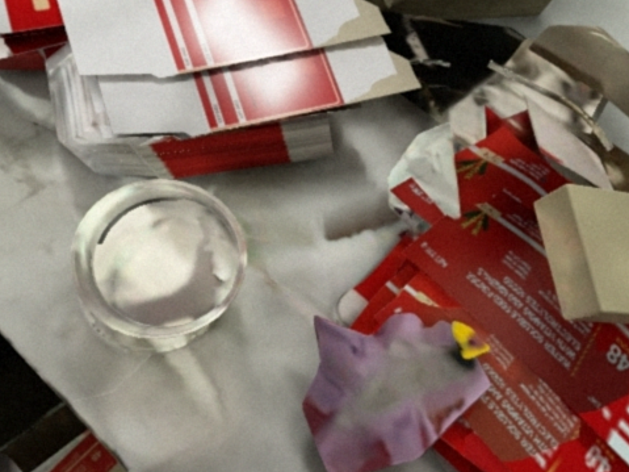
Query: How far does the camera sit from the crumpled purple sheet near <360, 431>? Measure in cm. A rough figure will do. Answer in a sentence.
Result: Along the camera's viewing axis, the crumpled purple sheet near <360, 431> is 26 centimetres out.
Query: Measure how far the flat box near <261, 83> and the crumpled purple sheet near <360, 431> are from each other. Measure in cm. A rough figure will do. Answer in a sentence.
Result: From the flat box near <261, 83> to the crumpled purple sheet near <360, 431> it is 23 centimetres.
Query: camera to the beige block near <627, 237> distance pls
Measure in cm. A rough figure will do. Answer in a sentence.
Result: In this image, the depth of the beige block near <627, 237> is roughly 27 centimetres.
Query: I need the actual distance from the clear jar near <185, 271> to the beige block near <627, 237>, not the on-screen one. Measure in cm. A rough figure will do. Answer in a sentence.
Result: The 3D distance between the clear jar near <185, 271> and the beige block near <627, 237> comes to 28 centimetres.
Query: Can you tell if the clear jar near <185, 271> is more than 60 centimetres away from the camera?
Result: no
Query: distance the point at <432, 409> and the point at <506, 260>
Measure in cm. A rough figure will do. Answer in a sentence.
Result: Going straight from the point at <432, 409> to the point at <506, 260> covers 12 centimetres.
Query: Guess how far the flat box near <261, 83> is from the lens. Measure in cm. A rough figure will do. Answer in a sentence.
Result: The depth of the flat box near <261, 83> is 30 centimetres.
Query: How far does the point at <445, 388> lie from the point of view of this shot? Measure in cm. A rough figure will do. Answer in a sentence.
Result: The estimated depth of the point at <445, 388> from the camera is 27 centimetres.
